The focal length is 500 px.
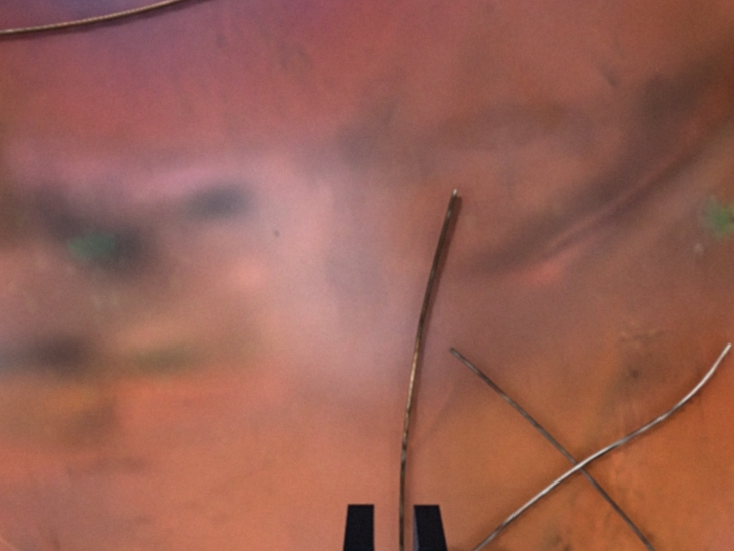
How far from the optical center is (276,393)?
21.0 cm

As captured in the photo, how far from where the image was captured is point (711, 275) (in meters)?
0.196

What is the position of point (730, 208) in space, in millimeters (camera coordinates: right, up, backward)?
(143, 27, -192)

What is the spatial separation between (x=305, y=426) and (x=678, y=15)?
216mm

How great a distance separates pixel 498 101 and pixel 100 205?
16.1cm

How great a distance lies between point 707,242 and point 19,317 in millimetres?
278

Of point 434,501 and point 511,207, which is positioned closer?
point 511,207

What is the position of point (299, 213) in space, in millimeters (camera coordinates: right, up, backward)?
(-27, 25, -198)

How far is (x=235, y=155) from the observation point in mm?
195

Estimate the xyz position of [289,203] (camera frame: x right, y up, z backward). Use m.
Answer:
(-0.030, 0.028, -0.197)

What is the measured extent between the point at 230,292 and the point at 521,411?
128mm

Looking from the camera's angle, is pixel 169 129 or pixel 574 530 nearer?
pixel 169 129

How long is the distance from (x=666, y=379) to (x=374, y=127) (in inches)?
6.19

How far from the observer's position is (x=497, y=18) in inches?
7.23

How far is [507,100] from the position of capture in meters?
0.188

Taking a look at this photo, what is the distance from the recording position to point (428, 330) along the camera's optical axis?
20.3cm

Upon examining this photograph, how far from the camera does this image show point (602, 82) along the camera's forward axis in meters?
0.186

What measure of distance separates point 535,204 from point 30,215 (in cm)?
19.9

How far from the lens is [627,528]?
0.214 meters

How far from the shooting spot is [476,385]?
0.206m
